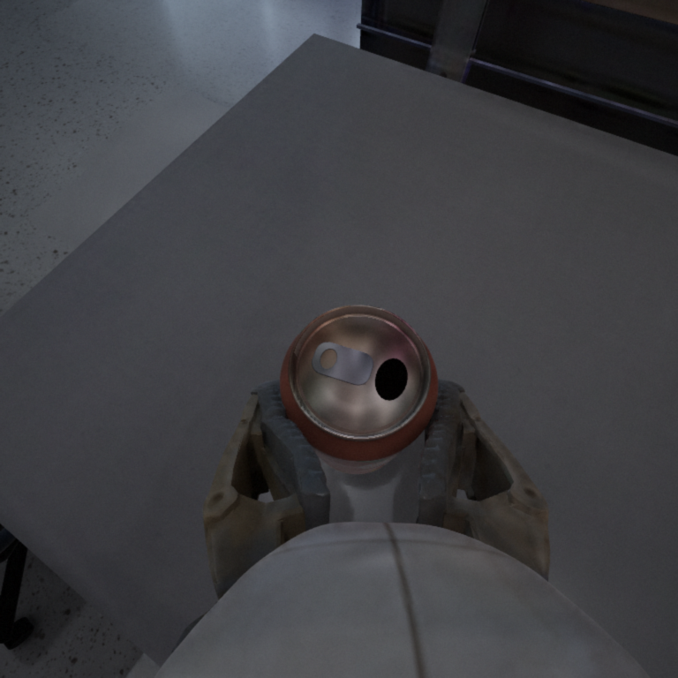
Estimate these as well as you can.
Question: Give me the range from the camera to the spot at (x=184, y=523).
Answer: 24 cm.

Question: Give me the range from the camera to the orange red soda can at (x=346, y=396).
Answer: 13 cm.

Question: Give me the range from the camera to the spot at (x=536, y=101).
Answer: 79 cm.

